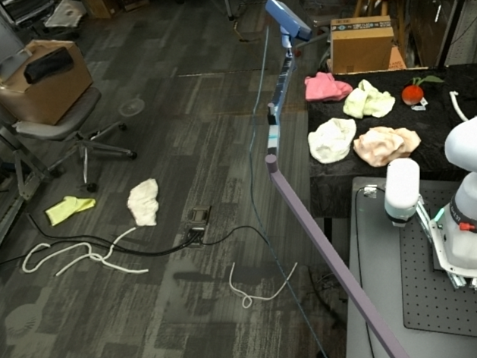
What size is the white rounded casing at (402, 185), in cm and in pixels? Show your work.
Real size ≈ 20.2 cm
Endpoints: (399, 226), (404, 158)
Apparent size = √((404 - 399)² + (226 - 158)²) = 68 px
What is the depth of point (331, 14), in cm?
265.3
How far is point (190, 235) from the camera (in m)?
2.210
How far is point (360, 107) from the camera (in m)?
1.402
